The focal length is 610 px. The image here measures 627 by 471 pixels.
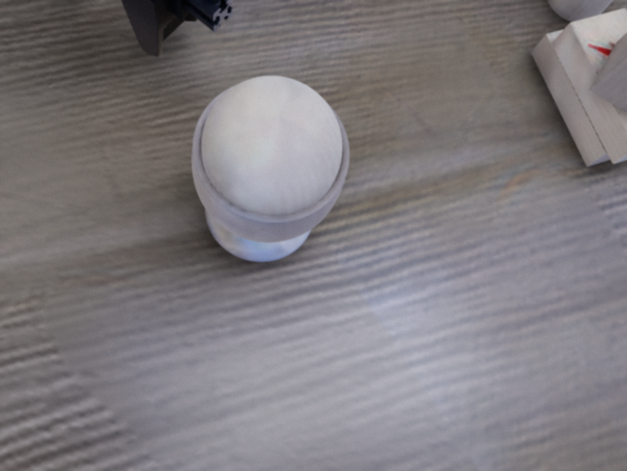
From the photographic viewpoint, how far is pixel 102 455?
0.208 m

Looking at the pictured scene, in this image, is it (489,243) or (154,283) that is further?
(489,243)

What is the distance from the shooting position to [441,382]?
232mm

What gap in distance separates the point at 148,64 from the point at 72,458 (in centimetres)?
15.4

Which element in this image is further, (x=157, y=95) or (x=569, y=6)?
(x=569, y=6)

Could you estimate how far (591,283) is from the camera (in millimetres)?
254

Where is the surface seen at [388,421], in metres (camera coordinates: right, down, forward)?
(0.027, 0.068, 0.225)

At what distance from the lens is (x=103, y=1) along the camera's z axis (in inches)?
10.18

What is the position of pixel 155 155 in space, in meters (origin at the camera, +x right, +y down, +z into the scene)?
(-0.063, -0.032, 0.242)

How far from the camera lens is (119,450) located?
20.9 centimetres

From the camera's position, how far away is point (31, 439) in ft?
0.675

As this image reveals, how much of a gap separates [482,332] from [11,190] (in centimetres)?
18.8

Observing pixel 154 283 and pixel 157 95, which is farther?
pixel 157 95

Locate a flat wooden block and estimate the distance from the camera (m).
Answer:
[558,86], 0.272 m

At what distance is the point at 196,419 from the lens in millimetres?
215

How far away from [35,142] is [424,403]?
179 mm

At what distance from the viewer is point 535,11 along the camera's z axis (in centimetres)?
29.1

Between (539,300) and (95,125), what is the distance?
0.627 ft
